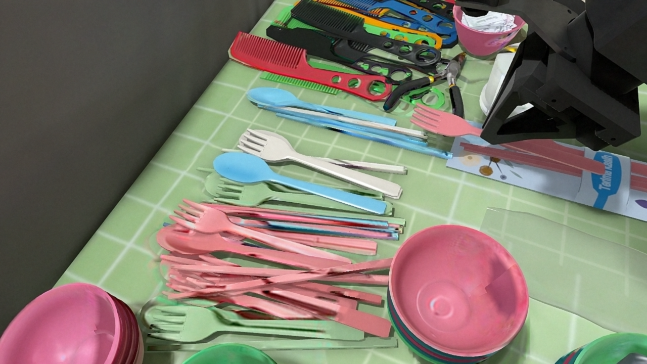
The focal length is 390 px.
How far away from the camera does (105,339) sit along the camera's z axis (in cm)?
27.7

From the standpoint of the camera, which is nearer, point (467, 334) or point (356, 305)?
point (467, 334)

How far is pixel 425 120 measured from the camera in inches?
13.47

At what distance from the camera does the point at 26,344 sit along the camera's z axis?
25.3 cm

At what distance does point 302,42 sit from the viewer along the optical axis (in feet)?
1.557

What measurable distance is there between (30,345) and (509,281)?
1.003 feet

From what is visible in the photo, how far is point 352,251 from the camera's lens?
32.3 cm

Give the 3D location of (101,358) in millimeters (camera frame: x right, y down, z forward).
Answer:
(-153, 122, 271)

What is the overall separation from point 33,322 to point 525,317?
0.303 meters

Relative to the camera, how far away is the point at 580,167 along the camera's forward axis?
1.046 feet

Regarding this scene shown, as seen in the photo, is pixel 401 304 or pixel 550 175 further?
pixel 550 175

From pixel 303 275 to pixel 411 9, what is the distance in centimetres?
37.1

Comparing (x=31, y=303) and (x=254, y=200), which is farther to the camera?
(x=254, y=200)

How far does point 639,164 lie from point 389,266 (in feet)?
0.797

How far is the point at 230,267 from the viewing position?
12.08 inches

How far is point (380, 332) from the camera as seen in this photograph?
0.275m

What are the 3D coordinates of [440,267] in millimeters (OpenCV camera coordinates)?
(79, 58, 265)

